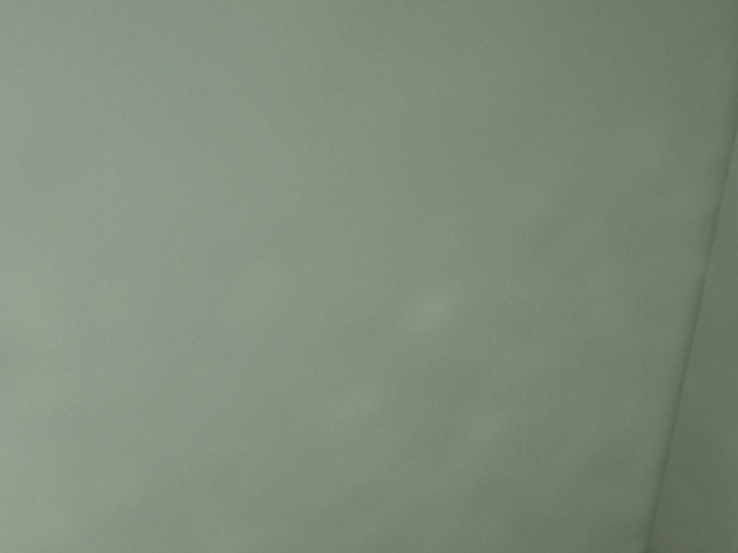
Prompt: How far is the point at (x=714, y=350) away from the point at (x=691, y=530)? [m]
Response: 0.47 m

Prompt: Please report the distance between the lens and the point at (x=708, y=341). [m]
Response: 2.08 m

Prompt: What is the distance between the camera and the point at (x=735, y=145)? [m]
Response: 1.86 m

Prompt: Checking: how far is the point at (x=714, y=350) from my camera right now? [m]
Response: 2.07 m

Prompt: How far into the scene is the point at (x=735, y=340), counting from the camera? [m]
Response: 2.00 m

